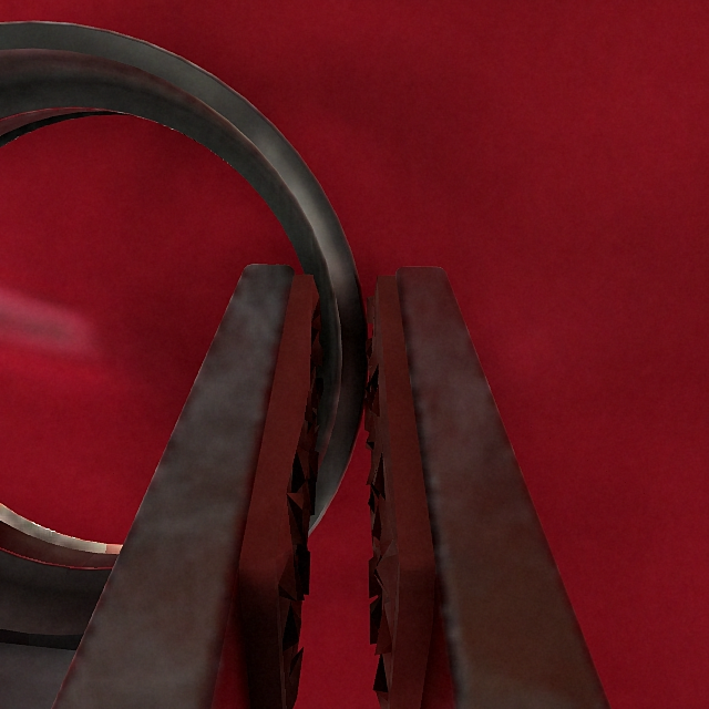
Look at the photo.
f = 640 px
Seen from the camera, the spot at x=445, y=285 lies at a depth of 6 centimeters.
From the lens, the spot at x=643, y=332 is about 12 centimeters away.
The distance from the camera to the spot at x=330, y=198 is 12 centimeters.
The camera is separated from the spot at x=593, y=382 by 12 centimeters.
